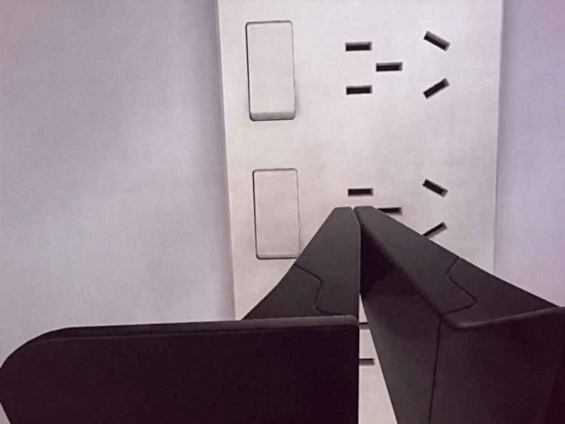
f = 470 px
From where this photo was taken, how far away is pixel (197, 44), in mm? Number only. 170
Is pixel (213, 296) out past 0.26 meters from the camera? No.
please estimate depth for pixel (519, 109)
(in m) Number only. 0.170
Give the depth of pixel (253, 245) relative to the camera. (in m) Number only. 0.154
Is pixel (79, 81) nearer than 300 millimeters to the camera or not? Yes.
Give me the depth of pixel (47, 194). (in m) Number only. 0.180
